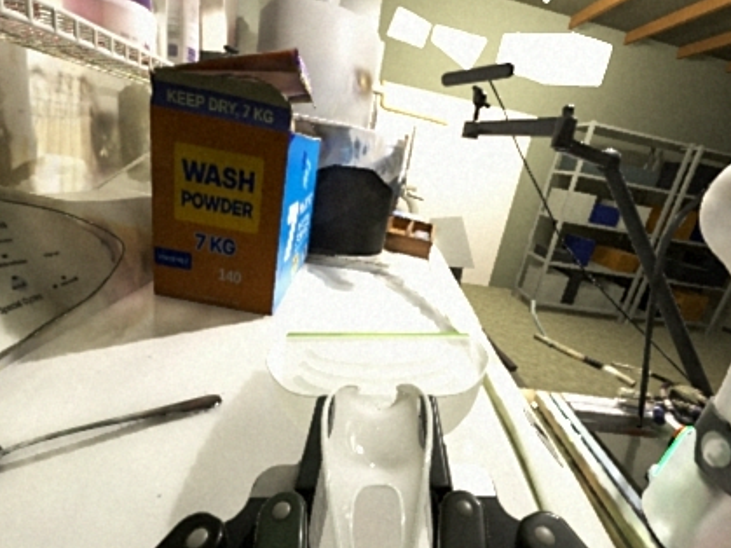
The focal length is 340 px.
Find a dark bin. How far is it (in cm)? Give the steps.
Pixel: (342, 173)
Edge pixels: (349, 126), (349, 256)
Apparent size = 256 − 126 = 130 px
Physical size ≈ 27.0 cm
Distance from the camera = focal length × physical size / apparent size = 340 × 27.0 / 130 = 70.6 cm
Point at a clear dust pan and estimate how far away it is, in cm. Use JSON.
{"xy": [395, 360], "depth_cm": 32.7}
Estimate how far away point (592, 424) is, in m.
0.55
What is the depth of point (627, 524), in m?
0.37
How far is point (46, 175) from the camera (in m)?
0.71
